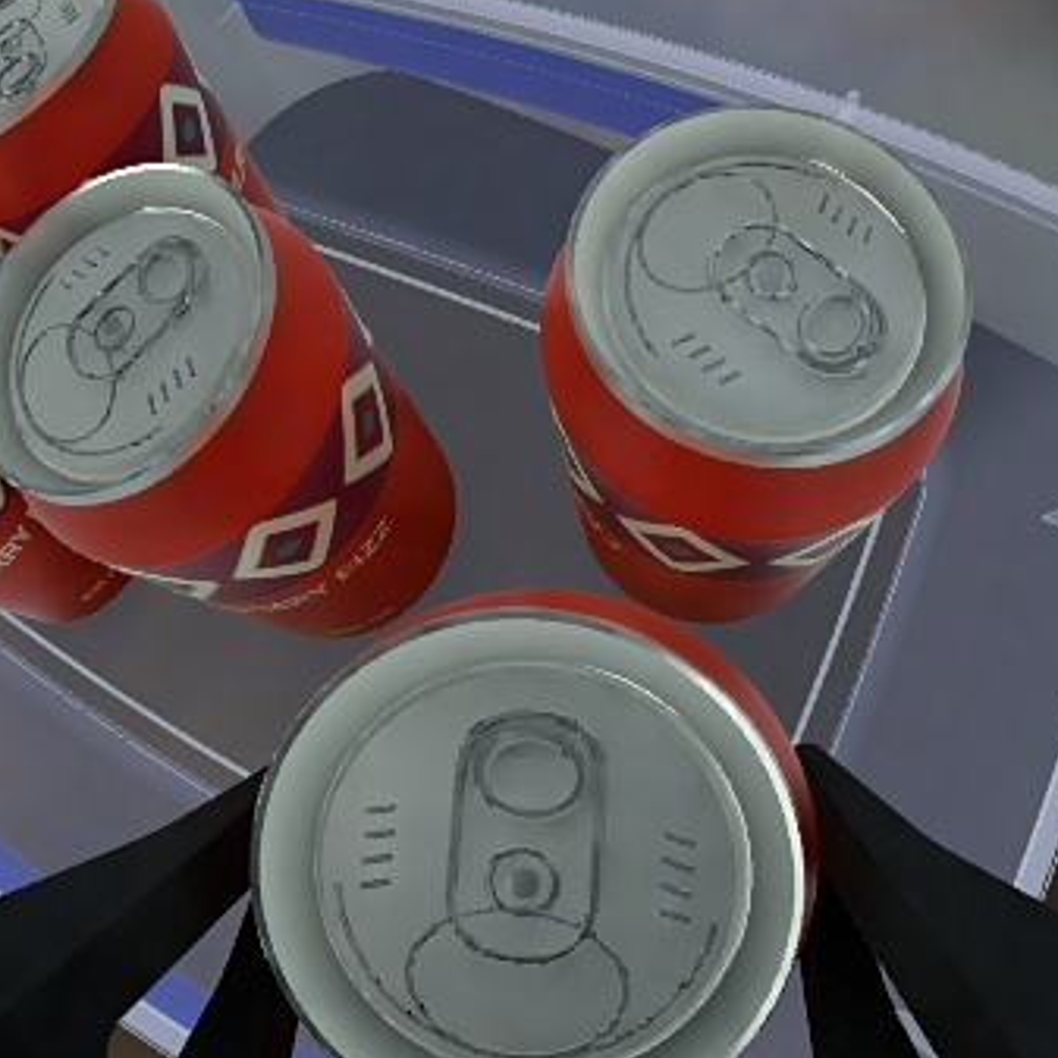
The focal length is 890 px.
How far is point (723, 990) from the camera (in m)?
0.079
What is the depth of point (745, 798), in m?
0.084
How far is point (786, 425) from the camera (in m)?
0.110
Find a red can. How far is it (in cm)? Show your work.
Pixel: (707, 315)
Edges: (552, 406), (972, 301)
Apparent span = √((972 - 552)² + (406 - 301)²) = 433 px
Real span ≈ 6.0 cm
Distance = focal length × real span / apparent span = 890 × 6.0 / 433 = 12.3 cm
